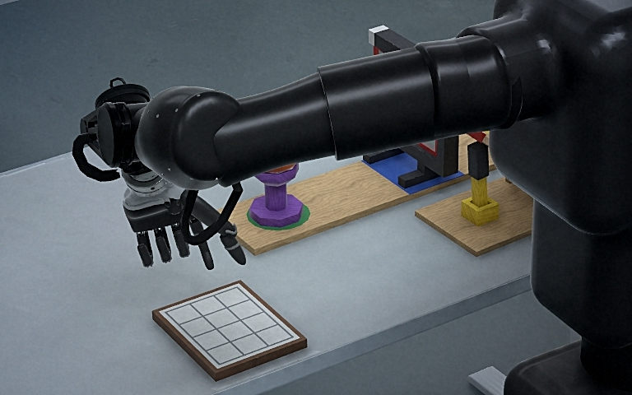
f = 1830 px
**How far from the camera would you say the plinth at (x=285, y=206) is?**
roughly 2.31 m

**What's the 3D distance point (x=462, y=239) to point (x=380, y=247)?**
roughly 0.10 m

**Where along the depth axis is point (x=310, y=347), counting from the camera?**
roughly 2.08 m

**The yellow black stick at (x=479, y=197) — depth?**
roughly 2.28 m

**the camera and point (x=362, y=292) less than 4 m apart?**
yes

